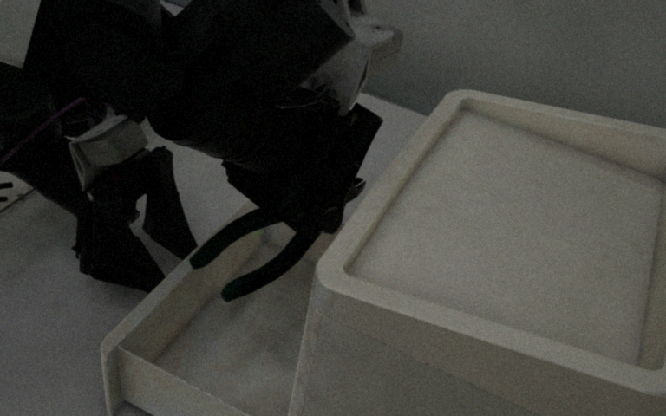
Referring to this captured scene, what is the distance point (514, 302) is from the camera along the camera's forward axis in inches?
15.54

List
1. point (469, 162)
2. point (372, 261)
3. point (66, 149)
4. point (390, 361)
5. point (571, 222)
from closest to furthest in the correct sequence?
point (390, 361) → point (372, 261) → point (571, 222) → point (469, 162) → point (66, 149)

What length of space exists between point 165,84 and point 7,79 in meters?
0.290

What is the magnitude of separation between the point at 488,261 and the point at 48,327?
1.408 ft

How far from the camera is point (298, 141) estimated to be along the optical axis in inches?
18.06

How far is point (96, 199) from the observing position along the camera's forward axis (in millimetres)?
570

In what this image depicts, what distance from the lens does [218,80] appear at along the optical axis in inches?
14.99

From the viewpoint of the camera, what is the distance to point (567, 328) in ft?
1.263

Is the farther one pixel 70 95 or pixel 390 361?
pixel 70 95

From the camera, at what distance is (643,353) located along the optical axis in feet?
1.206

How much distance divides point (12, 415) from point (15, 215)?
0.258 m

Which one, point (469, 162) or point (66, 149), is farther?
point (66, 149)

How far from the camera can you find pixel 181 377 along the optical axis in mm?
601

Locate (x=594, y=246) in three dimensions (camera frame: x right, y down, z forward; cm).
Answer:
(17.2, 2.5, 44.6)

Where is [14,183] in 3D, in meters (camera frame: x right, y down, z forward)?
(-0.365, -0.028, 0.776)

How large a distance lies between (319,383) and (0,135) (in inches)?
14.23

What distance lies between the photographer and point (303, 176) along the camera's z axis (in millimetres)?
472

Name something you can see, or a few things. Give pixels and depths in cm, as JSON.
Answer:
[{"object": "green handled cutting pliers", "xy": [288, 258], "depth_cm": 53.3}]
